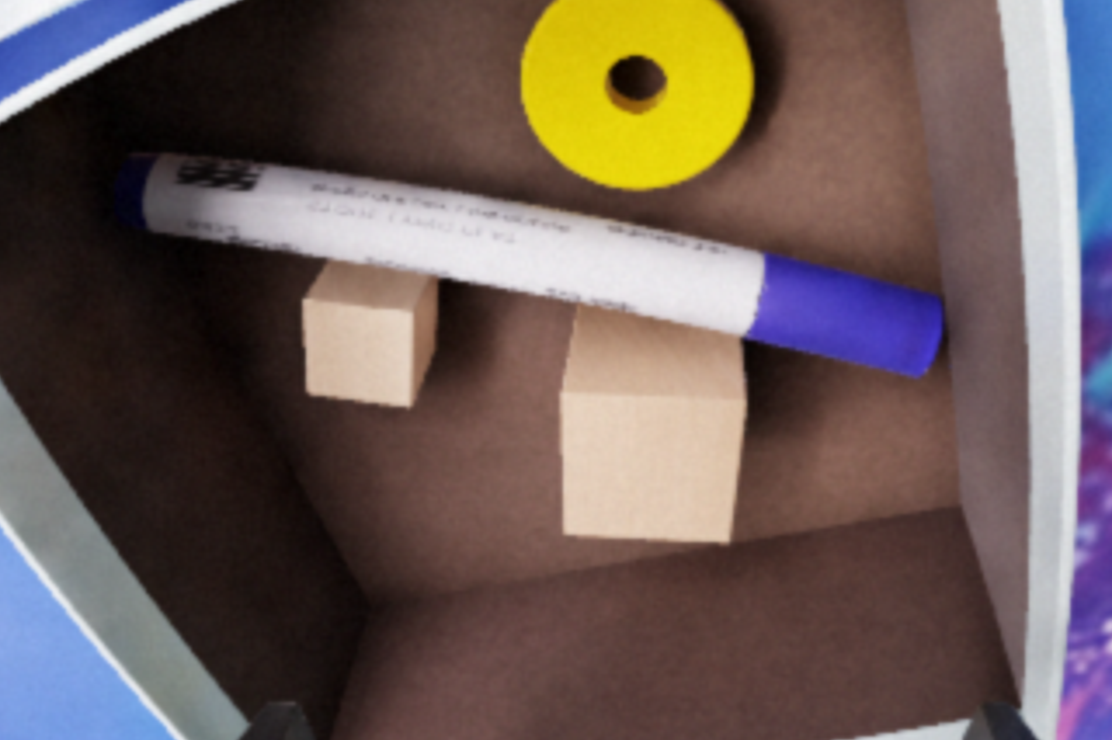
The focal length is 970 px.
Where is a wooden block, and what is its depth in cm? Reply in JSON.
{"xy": [661, 436], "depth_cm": 15.5}
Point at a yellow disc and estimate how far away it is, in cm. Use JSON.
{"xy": [589, 109], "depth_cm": 14.2}
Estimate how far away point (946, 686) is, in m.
0.170
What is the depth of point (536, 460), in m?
0.198
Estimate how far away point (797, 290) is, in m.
0.156
